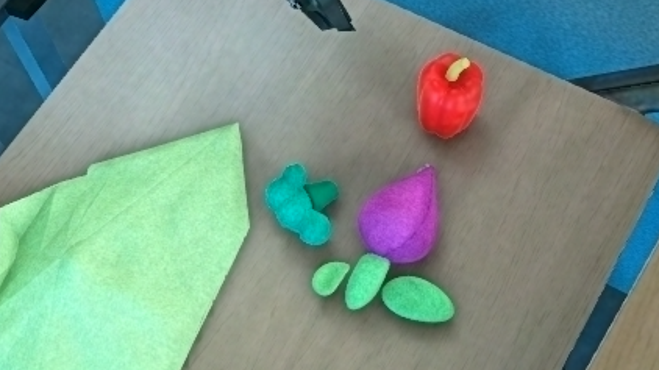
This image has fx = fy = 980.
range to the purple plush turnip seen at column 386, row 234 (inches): 26.4
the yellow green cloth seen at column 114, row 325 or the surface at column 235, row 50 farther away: surface at column 235, row 50
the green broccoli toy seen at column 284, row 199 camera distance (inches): 27.2
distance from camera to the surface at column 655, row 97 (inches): 28.5
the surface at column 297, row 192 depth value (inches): 27.4
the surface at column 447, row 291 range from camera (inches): 27.4
